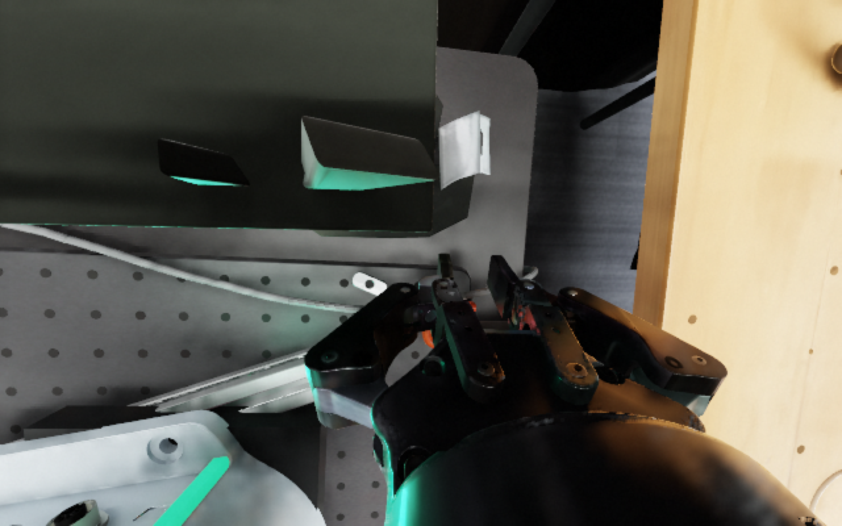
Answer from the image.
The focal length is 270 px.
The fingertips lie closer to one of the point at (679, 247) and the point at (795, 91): the point at (679, 247).
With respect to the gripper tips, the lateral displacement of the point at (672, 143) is 158 millimetres right.
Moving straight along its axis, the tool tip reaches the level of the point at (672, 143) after 65 millimetres.
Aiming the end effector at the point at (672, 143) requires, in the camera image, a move up.
